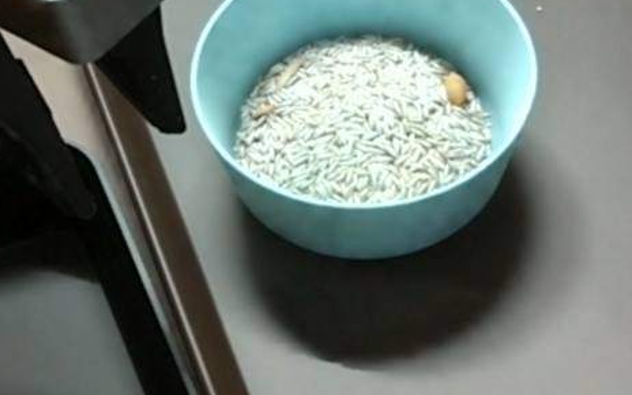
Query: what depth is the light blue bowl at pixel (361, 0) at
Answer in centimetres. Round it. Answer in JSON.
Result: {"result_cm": 83}
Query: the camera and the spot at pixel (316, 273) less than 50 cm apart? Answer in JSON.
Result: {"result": false}
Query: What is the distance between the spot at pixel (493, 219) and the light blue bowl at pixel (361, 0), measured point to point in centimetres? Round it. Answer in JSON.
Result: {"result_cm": 10}
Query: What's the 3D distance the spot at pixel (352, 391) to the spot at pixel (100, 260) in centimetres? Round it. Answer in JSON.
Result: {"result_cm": 10}
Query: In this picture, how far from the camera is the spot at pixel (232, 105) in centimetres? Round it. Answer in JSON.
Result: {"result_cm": 82}
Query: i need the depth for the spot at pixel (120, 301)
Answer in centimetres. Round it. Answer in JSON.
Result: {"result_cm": 78}
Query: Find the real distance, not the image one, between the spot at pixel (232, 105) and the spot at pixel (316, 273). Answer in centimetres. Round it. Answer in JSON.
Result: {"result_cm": 7}
